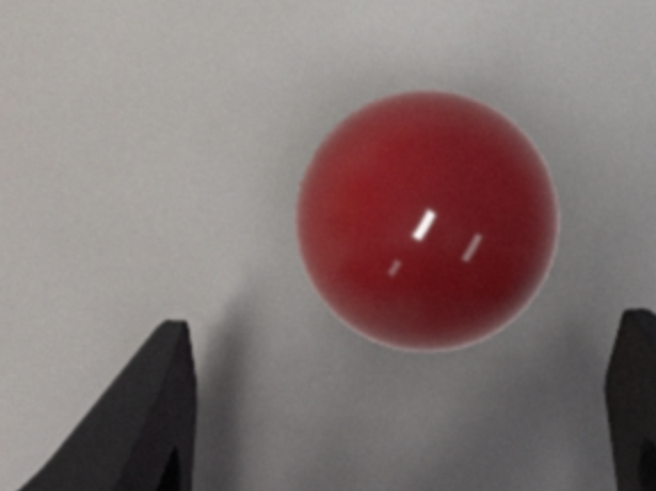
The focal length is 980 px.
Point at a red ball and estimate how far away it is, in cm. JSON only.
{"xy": [385, 245], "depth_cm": 11.6}
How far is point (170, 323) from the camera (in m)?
0.12
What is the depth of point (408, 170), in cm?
11.6
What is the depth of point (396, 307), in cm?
11.9
